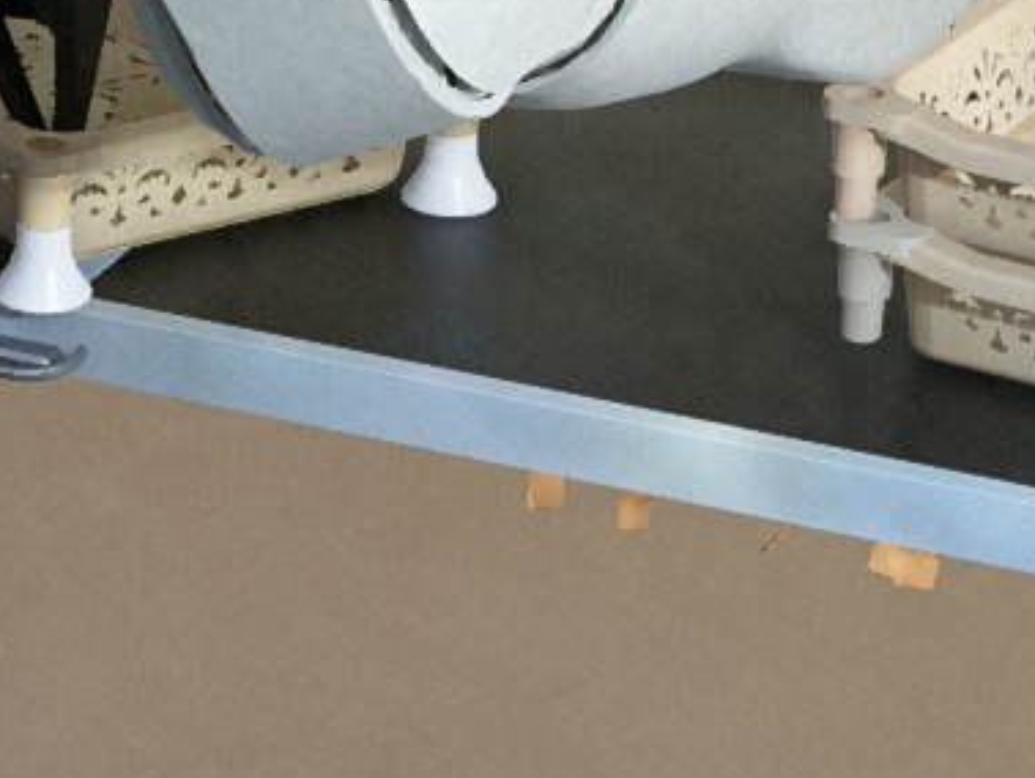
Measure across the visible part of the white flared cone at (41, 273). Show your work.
Real size ≈ 2.8 cm
Opposite edges: (39, 311), (44, 230)
Size in the image = sqrt((44 - 39)^2 + (311 - 230)^2) = 81 px
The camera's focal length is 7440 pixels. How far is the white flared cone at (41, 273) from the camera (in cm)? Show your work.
Distance = focal length * real size / size in the image = 7440 * 2.8 / 81 = 257.2 cm
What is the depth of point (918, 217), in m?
2.507
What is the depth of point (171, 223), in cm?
257.9
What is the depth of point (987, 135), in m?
2.473
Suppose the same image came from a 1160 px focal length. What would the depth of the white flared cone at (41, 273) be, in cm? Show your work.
Distance = focal length * real size / size in the image = 1160 * 2.8 / 81 = 40.1 cm
